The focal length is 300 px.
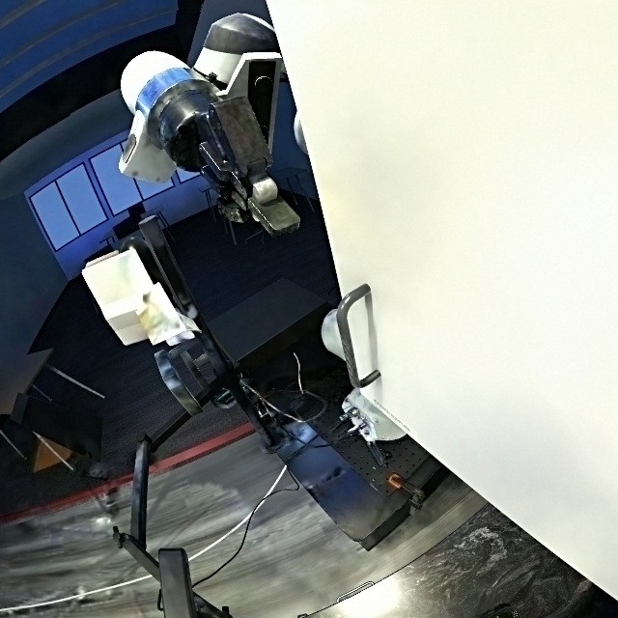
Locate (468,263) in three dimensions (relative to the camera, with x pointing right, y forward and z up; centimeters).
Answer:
(7.8, 13.4, 2.3)

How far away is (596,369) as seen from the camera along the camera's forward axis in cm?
8.8

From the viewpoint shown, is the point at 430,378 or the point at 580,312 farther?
the point at 430,378

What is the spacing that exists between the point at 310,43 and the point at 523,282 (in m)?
0.173

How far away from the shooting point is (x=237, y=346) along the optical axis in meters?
1.184

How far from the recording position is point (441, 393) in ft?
0.681

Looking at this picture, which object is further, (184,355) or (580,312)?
(184,355)

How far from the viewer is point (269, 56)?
224mm

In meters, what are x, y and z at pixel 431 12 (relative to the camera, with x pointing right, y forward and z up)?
(0.048, 0.071, 0.116)

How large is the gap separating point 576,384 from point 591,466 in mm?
61

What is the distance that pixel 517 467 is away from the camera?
0.526 ft

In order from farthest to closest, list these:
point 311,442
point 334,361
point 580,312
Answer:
point 334,361 > point 311,442 > point 580,312

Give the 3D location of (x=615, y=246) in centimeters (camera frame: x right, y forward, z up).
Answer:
(10.7, 6.5, 2.2)

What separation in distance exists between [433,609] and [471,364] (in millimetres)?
644

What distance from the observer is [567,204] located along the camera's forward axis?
7.6cm

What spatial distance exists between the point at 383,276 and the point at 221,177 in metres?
0.142

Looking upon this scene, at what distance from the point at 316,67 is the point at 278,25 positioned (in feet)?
0.161

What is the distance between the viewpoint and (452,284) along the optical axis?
0.493 ft

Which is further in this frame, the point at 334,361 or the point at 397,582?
the point at 334,361

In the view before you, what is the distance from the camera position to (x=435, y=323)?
0.585 feet

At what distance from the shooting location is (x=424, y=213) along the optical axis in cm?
14.3

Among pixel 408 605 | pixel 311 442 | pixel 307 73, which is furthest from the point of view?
pixel 311 442

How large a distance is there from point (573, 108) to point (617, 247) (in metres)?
0.049
